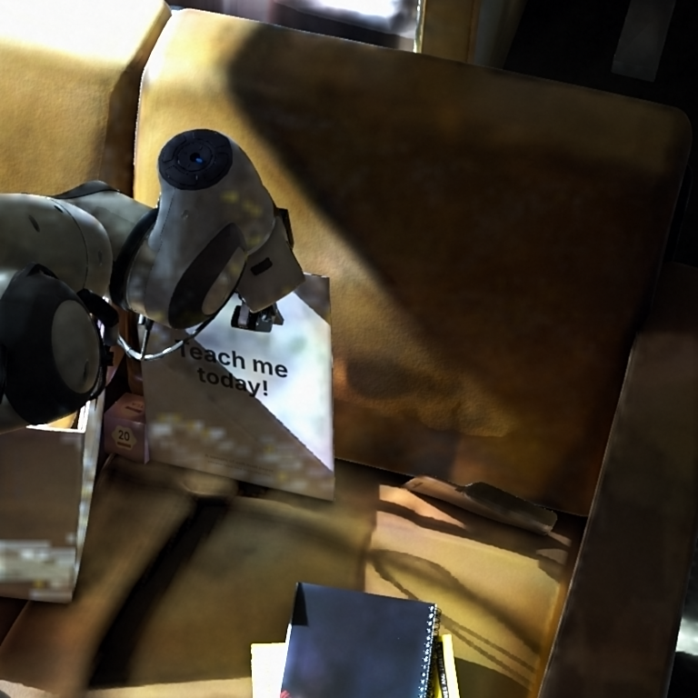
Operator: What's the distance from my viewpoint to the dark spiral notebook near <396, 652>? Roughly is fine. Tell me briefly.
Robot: The camera is separated from the dark spiral notebook near <396, 652> by 1.9 meters.
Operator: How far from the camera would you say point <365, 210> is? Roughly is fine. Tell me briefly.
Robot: In this image, the depth of point <365, 210> is roughly 2.0 meters.
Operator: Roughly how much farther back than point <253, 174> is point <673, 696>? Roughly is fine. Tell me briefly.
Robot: Measured from the camera, point <673, 696> sits behind point <253, 174> by 0.8 meters.
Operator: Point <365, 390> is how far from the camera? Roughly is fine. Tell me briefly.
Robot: From the lens, point <365, 390> is about 2.1 meters away.
